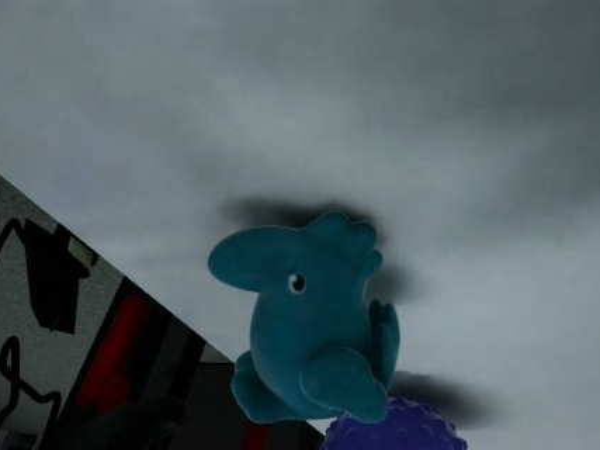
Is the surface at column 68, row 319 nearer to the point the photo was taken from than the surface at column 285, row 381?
no
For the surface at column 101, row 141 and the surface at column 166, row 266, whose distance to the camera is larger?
the surface at column 166, row 266
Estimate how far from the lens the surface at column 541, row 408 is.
28.6 cm
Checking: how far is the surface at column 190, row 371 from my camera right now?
48.9 cm
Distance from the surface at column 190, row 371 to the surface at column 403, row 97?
39.5 cm
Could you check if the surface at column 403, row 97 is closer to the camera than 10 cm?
no
